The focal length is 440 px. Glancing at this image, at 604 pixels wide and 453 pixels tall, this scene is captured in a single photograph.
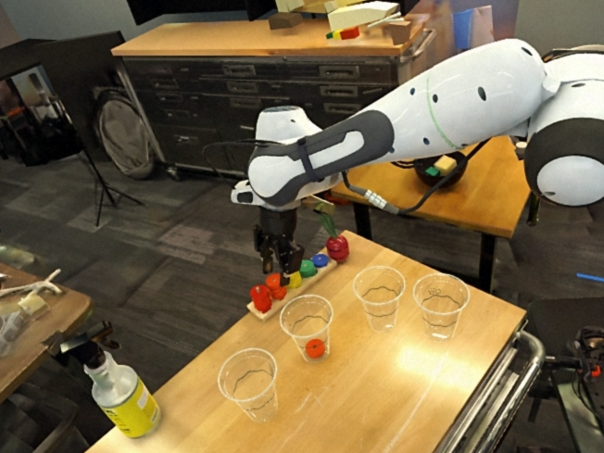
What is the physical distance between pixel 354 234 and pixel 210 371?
17.96 inches

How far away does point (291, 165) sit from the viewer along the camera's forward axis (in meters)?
0.63

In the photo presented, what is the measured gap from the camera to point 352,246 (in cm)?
103.4

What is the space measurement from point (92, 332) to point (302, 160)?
38.4 centimetres

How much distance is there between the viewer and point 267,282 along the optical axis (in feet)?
3.01

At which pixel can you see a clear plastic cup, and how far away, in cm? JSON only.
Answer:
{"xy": [379, 289], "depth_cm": 84.0}

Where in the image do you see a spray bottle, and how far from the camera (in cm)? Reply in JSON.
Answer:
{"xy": [119, 381], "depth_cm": 68.2}

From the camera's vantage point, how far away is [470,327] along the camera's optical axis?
31.59 inches

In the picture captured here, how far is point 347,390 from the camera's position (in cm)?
75.0

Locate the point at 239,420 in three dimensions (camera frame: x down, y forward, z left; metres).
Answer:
(0.329, 0.746, 0.106)

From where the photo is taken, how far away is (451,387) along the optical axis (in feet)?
2.36

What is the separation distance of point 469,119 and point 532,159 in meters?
0.09

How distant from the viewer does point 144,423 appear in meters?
0.73

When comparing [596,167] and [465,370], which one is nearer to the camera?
[596,167]

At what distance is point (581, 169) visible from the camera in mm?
421

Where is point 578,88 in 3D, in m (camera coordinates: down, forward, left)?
(-0.147, 0.457, -0.294)

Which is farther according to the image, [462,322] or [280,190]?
[462,322]

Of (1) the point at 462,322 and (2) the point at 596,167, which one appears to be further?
(1) the point at 462,322

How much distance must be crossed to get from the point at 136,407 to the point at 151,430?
73 millimetres
